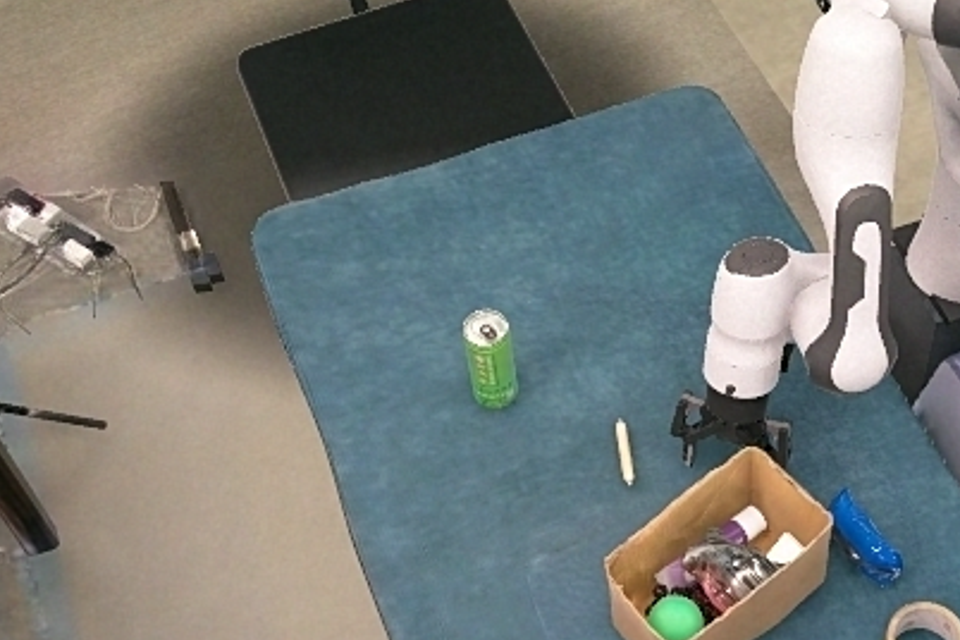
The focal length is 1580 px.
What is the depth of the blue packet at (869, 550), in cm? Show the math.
Actual size ≈ 11.6 cm
Edges: (831, 501), (892, 580)
Size in the image = √((892 − 831)² + (580 − 501)²) = 100 px
Distance = focal length × actual size / size in the image = 1580 × 11.6 / 100 = 183.3 cm
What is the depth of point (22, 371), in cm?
302.6
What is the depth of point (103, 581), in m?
2.744
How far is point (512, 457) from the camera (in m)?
1.997
